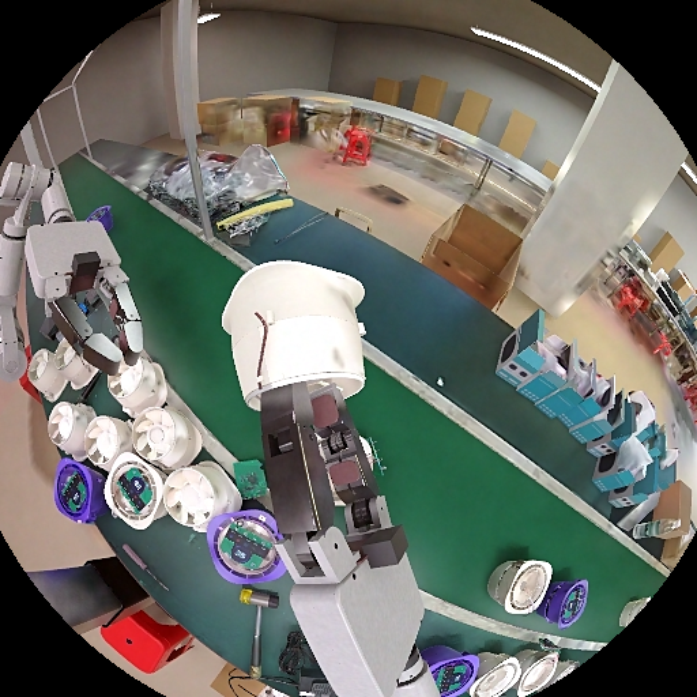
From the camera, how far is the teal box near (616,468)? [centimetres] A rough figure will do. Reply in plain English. Roughly 50 cm.
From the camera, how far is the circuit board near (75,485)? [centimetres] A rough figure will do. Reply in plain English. Roughly 32 cm.
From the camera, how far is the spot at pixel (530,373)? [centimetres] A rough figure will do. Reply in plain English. Roughly 66 cm.
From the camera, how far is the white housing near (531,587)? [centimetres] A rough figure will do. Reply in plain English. Roughly 36 cm.
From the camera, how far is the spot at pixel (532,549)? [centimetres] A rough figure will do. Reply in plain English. Roughly 48 cm.
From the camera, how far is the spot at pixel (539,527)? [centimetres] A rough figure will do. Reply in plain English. Roughly 51 cm.
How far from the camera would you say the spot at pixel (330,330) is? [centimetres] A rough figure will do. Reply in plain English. About 22 cm from the camera.
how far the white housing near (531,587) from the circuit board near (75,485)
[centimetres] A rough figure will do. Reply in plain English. They're about 108 cm apart.
